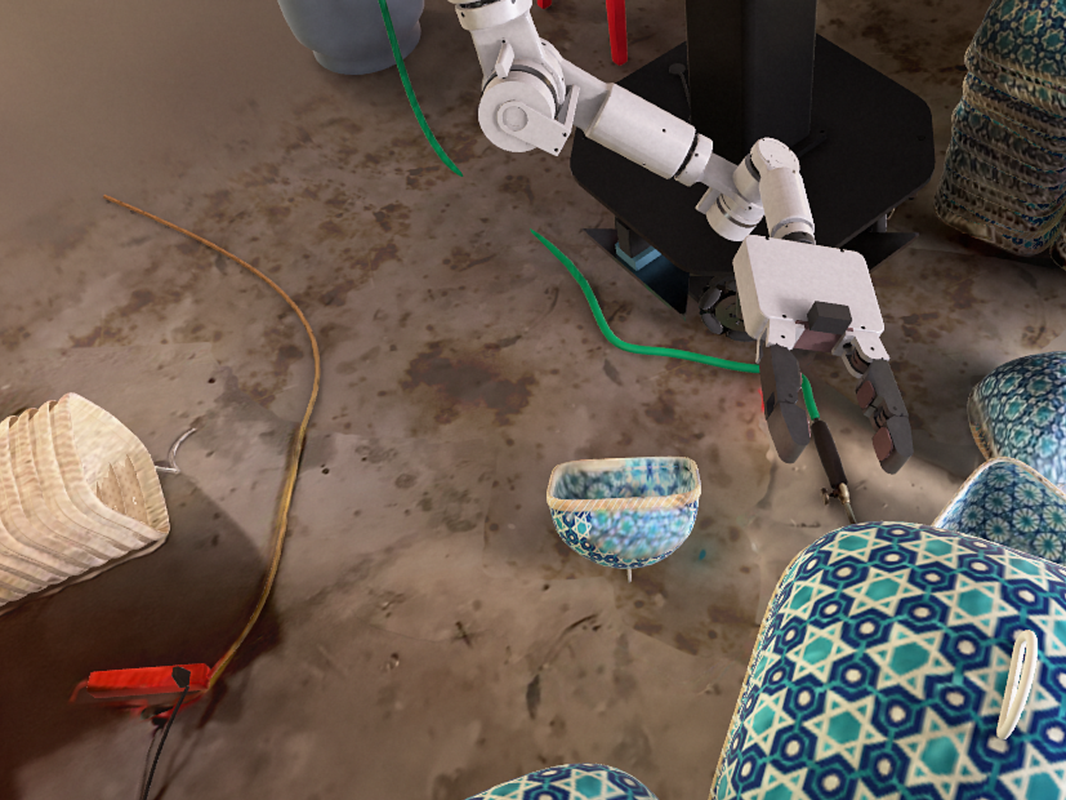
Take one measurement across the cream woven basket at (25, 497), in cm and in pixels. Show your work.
Physical size: about 26.6 cm
Edge pixels: (12, 415), (75, 575)
Size in pixels = sqrt((75 - 12)^2 + (575 - 415)^2) = 172 px
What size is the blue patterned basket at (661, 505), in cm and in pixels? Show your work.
Physical size: about 19.5 cm
Edge pixels: (553, 520), (695, 520)
Size in pixels = 695 - 553 = 142 px
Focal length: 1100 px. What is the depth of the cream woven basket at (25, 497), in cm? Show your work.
Depth = focal length * physical size / size in pixels = 1100 * 26.6 / 172 = 170.1 cm
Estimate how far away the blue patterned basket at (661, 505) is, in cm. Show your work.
Depth = focal length * physical size / size in pixels = 1100 * 19.5 / 142 = 151.1 cm
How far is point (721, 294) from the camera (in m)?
1.767
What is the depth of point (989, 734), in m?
0.450
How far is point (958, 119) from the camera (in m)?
1.787
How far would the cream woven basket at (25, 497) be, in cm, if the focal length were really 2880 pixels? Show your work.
Depth = focal length * physical size / size in pixels = 2880 * 26.6 / 172 = 445.4 cm
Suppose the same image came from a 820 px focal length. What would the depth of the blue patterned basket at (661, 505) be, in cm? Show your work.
Depth = focal length * physical size / size in pixels = 820 * 19.5 / 142 = 112.6 cm
